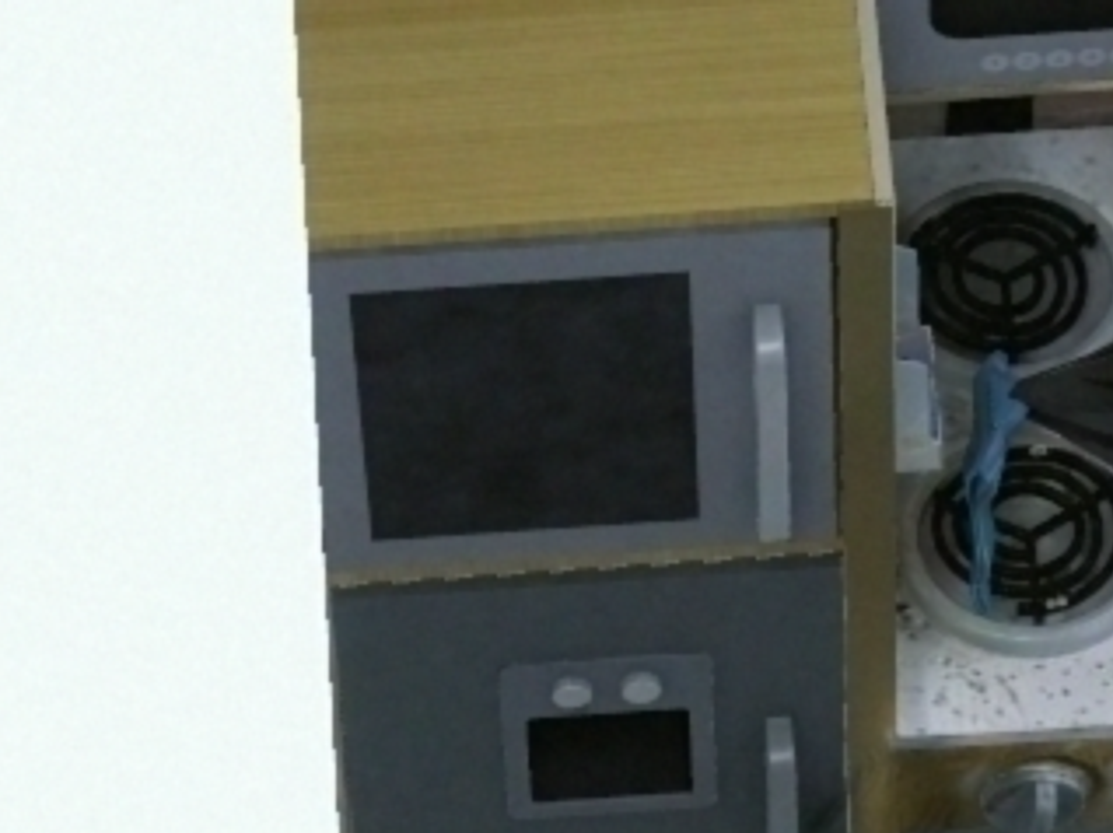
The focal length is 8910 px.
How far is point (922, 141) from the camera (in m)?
4.75
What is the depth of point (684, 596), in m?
4.42
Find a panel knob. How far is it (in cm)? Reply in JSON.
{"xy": [1055, 803], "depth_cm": 456.5}
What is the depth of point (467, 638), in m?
4.44
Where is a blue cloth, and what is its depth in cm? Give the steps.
Position in the image: (995, 411)
Endpoints: (973, 607), (1005, 357)
Size in the image = sqrt((1005 - 973)^2 + (607 - 357)^2) = 252 px
Real size ≈ 12.8 cm
Distance = focal length * real size / size in the image = 8910 * 12.8 / 252 = 452.6 cm
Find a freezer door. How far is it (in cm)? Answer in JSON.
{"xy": [456, 456], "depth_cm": 431.0}
